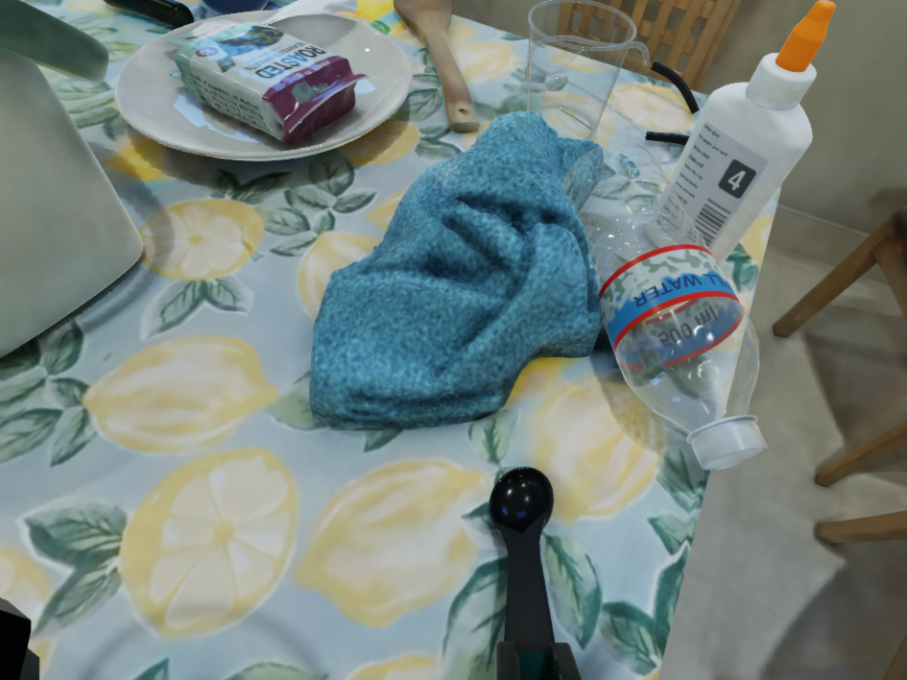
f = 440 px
[request] Describe the move, relative to the hand, that would put the fingertips at the clear plastic bottle at pixel column 661, row 349.
[reply] Right by 6.5cm, up by 11.7cm and forward by 4.0cm.
[request] To point the jaws dead-on at the blue cloth at pixel column 454, row 238, how much should they move horizontally and vertically in the tool frame?
[reply] Left by 3.4cm and up by 18.0cm.
[request] Sideways and up-down adjustment to point the claw at the clear container at pixel column 573, row 89?
[reply] Right by 4.7cm and up by 32.6cm.
